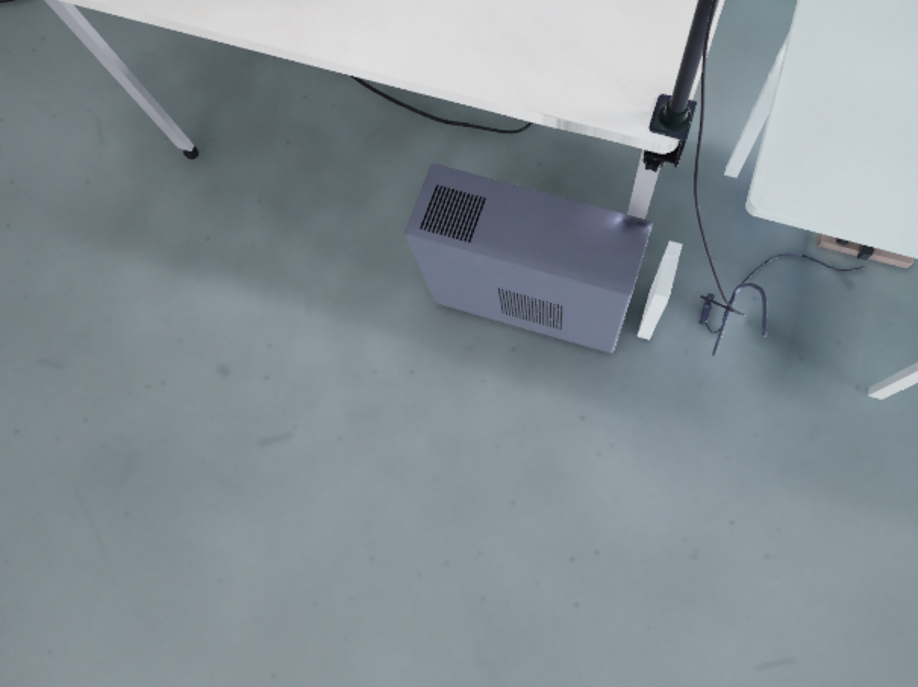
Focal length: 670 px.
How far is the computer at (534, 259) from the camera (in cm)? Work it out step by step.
True size ≈ 50.0 cm
Opposite edges: (407, 223), (634, 288)
Size in the image = sqrt((634 - 407)^2 + (288 - 223)^2) = 236 px
Depth = focal length * true size / size in the image = 670 * 50.0 / 236 = 141.9 cm
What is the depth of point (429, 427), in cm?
173.6
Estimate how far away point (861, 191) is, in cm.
105.7
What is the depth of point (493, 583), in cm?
163.3
